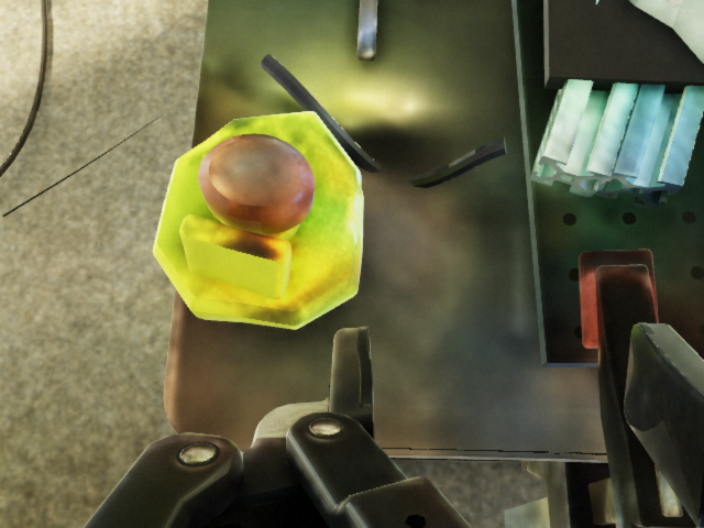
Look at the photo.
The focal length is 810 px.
How much depth separates pixel (296, 446) from the grey bar at (366, 33) in cm? Return JSON.

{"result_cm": 28.1}

how far the grey bar at (366, 33) from pixel (53, 287)
(in cm) Return JSON.

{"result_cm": 90.8}

Along the viewing direction, how far away is pixel (231, 227) in cm? Return JSON.

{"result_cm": 28.2}

